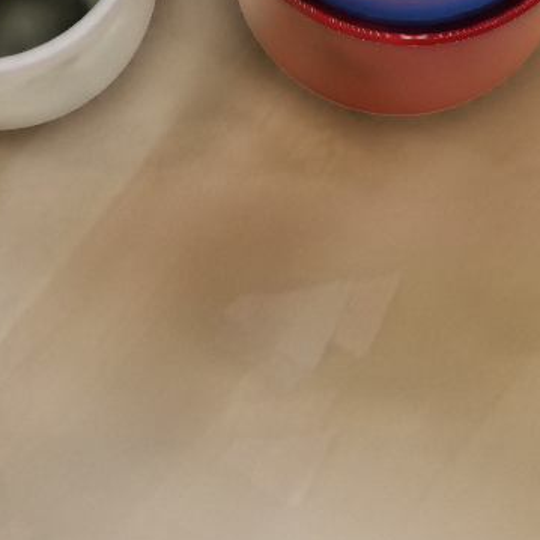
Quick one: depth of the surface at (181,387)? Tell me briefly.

72.0 centimetres or so.

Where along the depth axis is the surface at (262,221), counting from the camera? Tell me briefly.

That's 72.8 centimetres.

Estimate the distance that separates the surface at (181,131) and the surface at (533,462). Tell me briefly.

Close to 11.8 centimetres.

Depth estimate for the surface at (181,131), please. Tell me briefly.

Looks like 73.3 centimetres.

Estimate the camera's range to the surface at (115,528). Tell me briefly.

I'd estimate 71.3 centimetres.

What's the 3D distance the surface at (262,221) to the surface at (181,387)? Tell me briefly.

Straight line: 4.5 centimetres.

